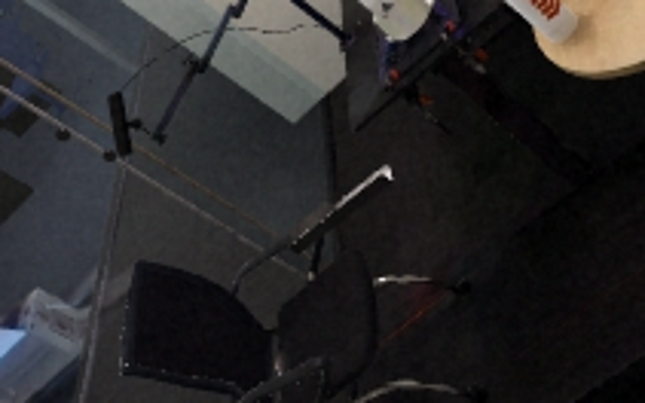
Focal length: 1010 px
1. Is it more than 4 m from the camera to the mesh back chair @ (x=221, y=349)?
No.
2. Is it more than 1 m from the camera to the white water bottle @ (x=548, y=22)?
Yes.
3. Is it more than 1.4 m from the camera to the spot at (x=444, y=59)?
Yes.
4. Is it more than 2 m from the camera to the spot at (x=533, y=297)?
Yes.
